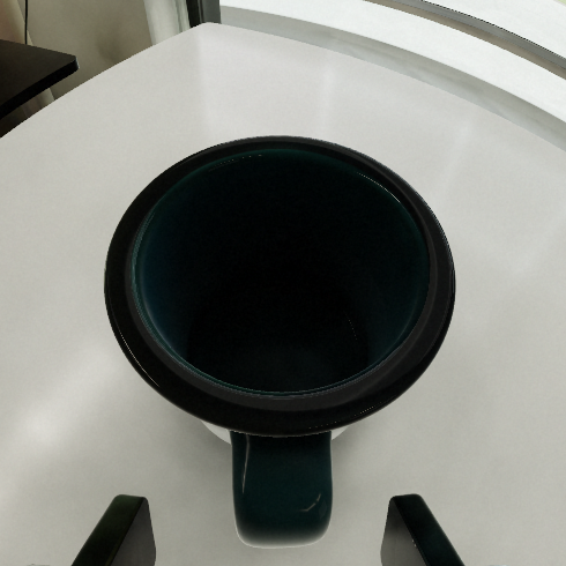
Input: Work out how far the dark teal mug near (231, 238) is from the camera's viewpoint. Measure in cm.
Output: roughly 16.1 centimetres
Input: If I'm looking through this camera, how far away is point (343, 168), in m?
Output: roughly 0.126 metres
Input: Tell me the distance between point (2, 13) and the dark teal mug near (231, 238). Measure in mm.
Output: roughly 1554 millimetres
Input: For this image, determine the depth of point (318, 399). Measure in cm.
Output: roughly 8.3 centimetres
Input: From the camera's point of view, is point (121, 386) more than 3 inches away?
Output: yes
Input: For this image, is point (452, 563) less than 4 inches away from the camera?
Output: yes
